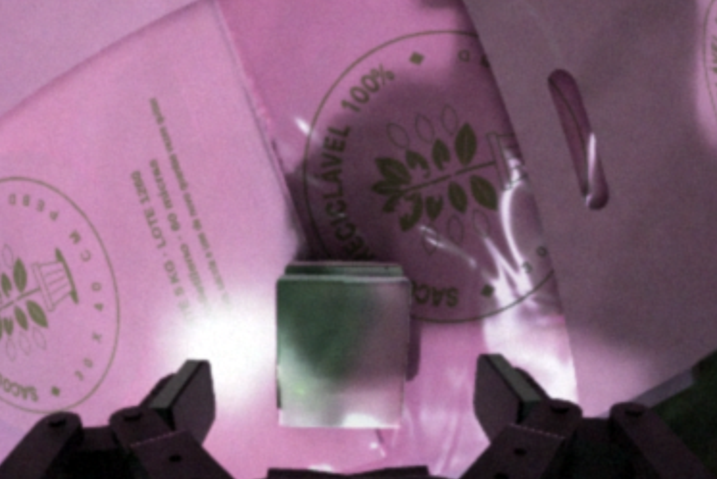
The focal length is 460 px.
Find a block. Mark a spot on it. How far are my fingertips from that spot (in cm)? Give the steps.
Where the fingertips would meet: at (344, 378), depth ≈ 15.0 cm
Block: at (343, 326), depth ≈ 20.4 cm
Ahead = object depth - fingertip depth = 20.4 - 15.0 = 5.4 cm
Right of the fingertips ≈ 0.1 cm
Down from the fingertips ≈ -1.2 cm
Total distance = √(ahead² + right² + down²) = √(5.4² + 0.1² + (-1.2)²) = 5.5 cm
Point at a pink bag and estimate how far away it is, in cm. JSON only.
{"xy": [671, 287], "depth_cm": 22.8}
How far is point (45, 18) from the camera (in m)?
0.212
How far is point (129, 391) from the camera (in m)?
0.253
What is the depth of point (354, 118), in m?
0.223
